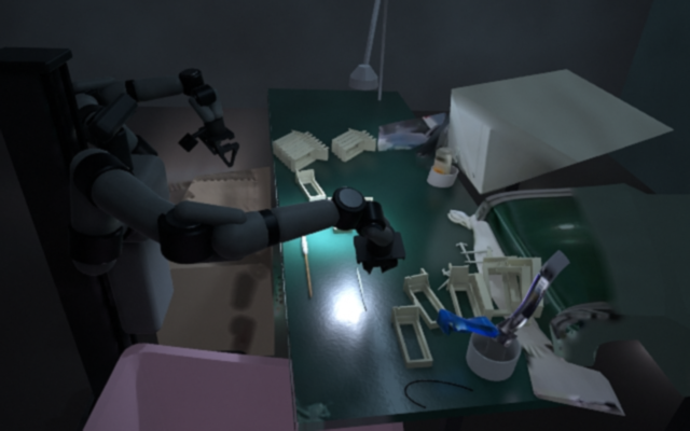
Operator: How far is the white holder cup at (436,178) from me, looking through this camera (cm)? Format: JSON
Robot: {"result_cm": 158.1}
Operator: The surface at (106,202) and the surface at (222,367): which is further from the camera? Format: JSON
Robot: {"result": "surface at (222,367)"}
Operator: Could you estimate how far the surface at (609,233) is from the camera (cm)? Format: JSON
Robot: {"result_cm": 119.3}
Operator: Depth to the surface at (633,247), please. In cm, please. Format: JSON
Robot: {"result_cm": 114.3}
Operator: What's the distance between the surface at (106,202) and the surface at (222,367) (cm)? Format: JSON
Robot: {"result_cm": 55.2}
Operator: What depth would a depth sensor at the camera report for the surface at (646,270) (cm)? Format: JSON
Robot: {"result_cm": 106.8}
